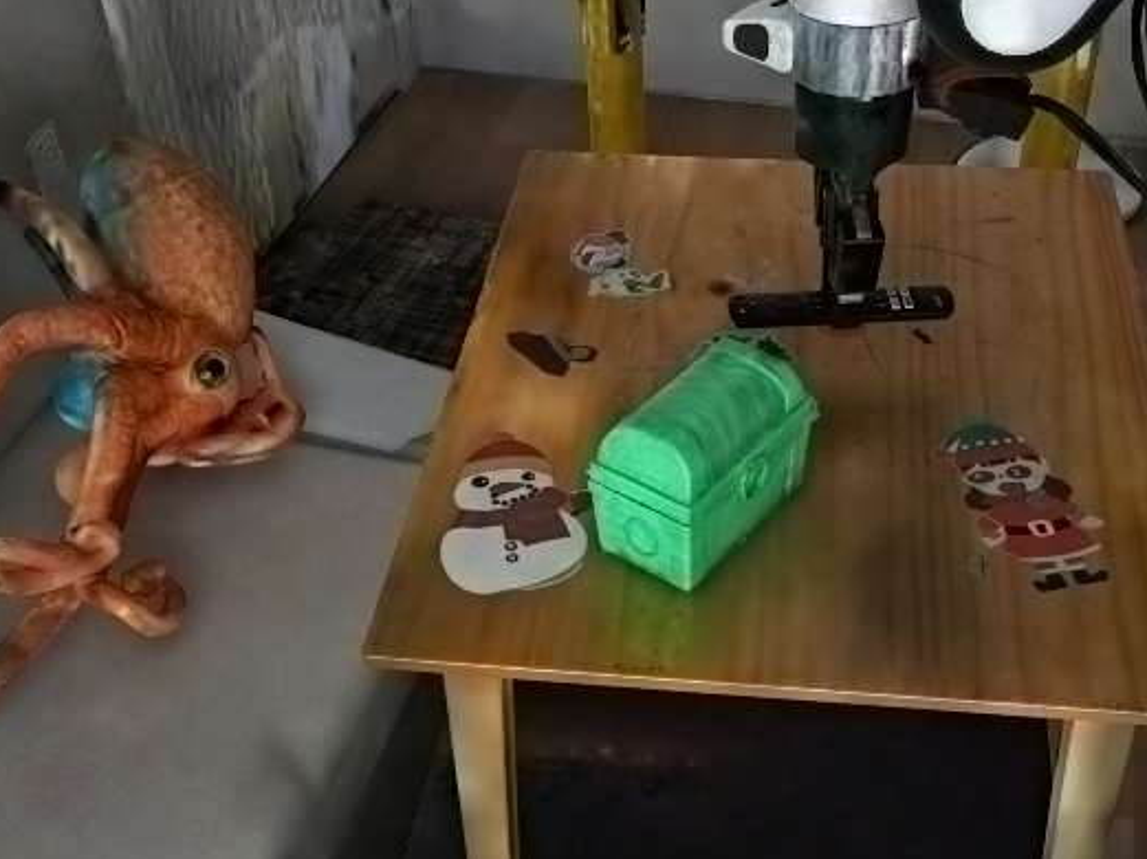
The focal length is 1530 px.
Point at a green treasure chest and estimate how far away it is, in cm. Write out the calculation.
Position in the image: (751, 426)
Endpoints: (610, 550), (794, 370)
Size in the image = sqrt((794 - 610)^2 + (550 - 370)^2) = 257 px
True size ≈ 15.9 cm
Distance = focal length * true size / size in the image = 1530 * 15.9 / 257 = 94.7 cm
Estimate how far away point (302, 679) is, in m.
1.584
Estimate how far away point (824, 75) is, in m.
0.932
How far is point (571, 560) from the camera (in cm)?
95.9
